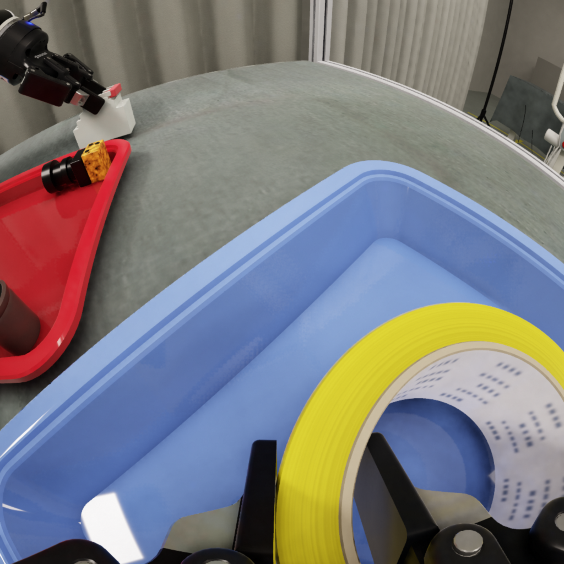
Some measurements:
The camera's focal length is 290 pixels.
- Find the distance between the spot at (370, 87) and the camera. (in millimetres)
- 436 mm
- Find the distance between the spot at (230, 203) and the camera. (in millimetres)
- 212 mm
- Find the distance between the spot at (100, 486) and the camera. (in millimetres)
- 91 mm
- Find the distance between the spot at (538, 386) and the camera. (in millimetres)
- 65 mm
